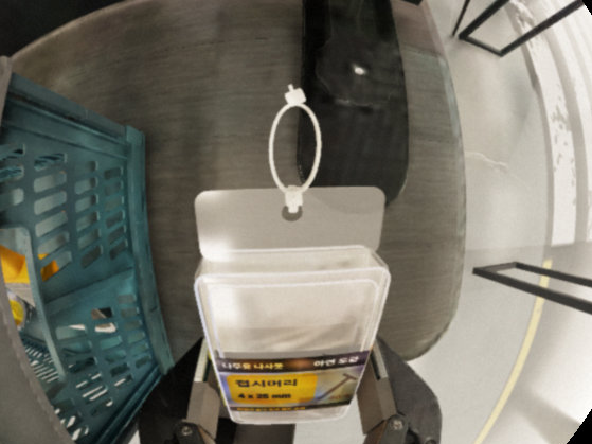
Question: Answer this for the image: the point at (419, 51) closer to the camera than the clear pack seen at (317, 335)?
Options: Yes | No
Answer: No

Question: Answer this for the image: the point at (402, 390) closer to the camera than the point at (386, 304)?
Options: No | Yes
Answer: Yes

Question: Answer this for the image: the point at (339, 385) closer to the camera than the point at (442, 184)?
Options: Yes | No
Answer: Yes

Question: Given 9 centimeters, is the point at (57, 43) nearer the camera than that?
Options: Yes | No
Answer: No

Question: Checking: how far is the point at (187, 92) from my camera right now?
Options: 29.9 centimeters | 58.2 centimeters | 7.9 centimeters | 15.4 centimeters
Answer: 15.4 centimeters

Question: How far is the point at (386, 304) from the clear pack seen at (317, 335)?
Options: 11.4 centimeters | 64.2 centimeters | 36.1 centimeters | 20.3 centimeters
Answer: 11.4 centimeters

